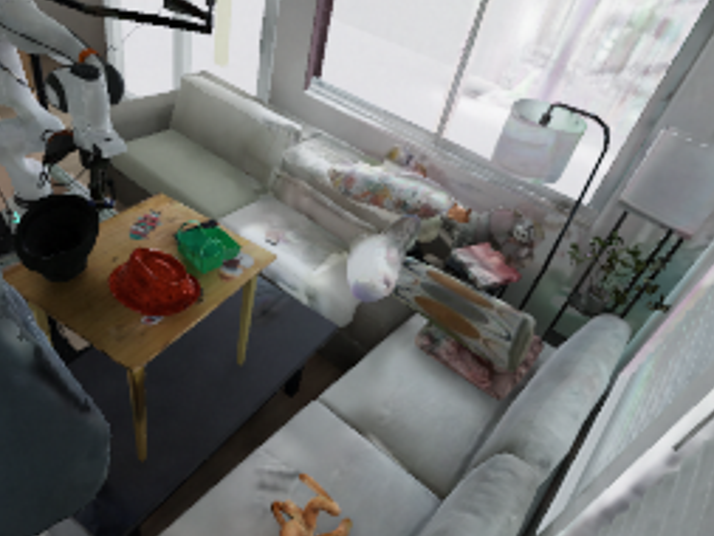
- 3D distance between the black hat at [57, 224] and the patterned cushion at [444, 308]: 5 ft.
- closer to viewer the black hat at [57, 224] vs the patterned cushion at [444, 308]: The black hat.
- farther object (the spot at pixel [565, 362] | the spot at pixel [328, 156]): The spot at pixel [328, 156].
- depth at the spot at pixel [266, 500]: 5 ft.
- farther object (the spot at pixel [176, 297] | the spot at pixel [153, 393]): The spot at pixel [153, 393].
- viewer distance to the spot at pixel [179, 218]: 5 ft.
- distance camera to the spot at pixel [464, 235]: 9 ft.
- true distance the spot at pixel [565, 362] to the spot at pixel [179, 218]: 5 ft.
